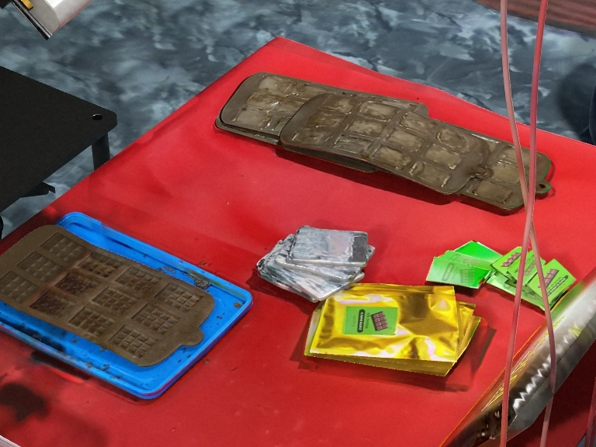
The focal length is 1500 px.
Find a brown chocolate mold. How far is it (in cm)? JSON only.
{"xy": [147, 320], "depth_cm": 135.4}
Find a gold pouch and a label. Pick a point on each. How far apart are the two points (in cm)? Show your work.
Gold pouch: at (362, 331), depth ≈ 132.5 cm
Label: at (461, 271), depth ≈ 141.0 cm
Gap in the image plane ≈ 10.9 cm
Depth gap = 141.0 - 132.5 = 8.5 cm
Distance = √(gap in the image plane² + depth gap²) = √(10.9² + 8.5²) = 13.8 cm
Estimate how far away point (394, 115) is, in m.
1.579
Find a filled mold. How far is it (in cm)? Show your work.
Pixel: (457, 150)
Edges: (296, 111), (488, 171)
Size in the image = √((488 - 296)² + (171 - 111)²) = 201 px
Actual size ≈ 21.8 cm
Depth = focal length × actual size / size in the image = 1500 × 21.8 / 201 = 162.7 cm
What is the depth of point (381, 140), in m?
1.545
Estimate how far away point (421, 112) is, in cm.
160.6
